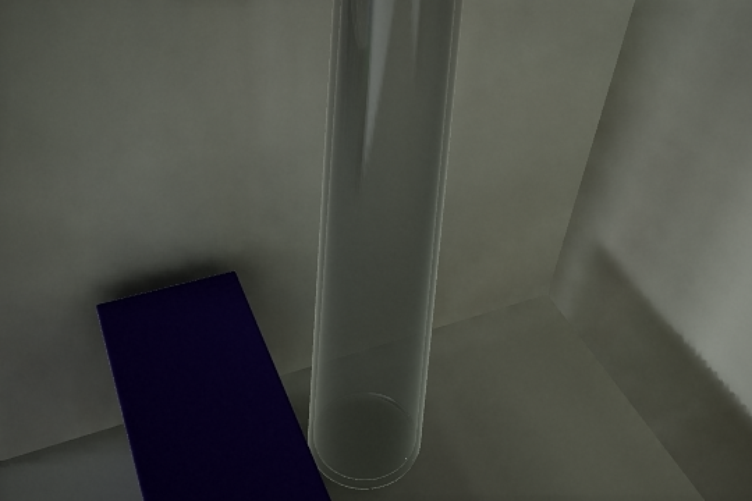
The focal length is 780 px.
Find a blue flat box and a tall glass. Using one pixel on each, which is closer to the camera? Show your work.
Blue flat box: pixel (206, 347), depth ≈ 23.6 cm
Tall glass: pixel (383, 233), depth ≈ 20.7 cm
Comparison: 20.7 < 23.6
Answer: tall glass
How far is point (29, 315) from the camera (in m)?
0.246
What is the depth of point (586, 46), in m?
0.278
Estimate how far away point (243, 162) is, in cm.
24.4
